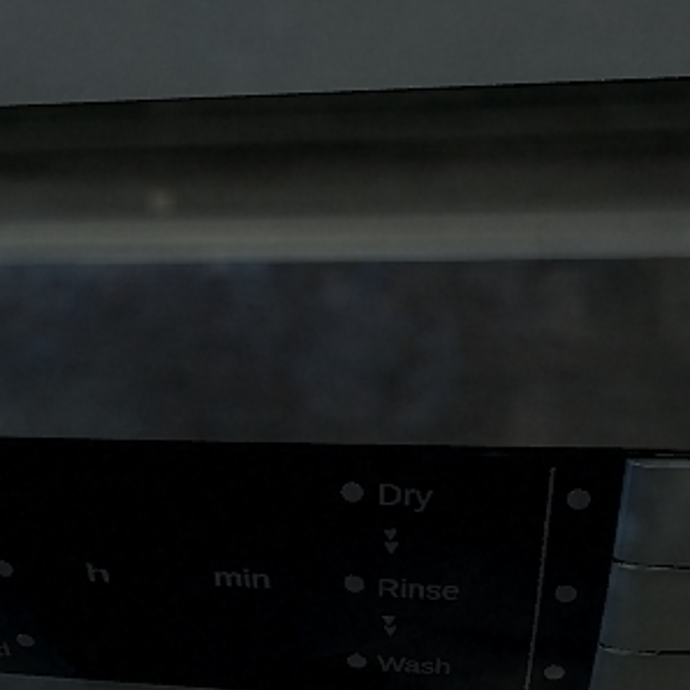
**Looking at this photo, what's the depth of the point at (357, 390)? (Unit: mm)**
80 mm.

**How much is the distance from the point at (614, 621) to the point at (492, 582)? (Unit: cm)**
1.7 cm.

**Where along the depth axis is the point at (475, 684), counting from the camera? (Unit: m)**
0.101 m.

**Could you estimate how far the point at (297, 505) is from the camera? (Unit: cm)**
8.7 cm.

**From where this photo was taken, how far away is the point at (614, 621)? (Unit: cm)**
9.2 cm.

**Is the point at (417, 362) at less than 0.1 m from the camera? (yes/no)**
Yes.

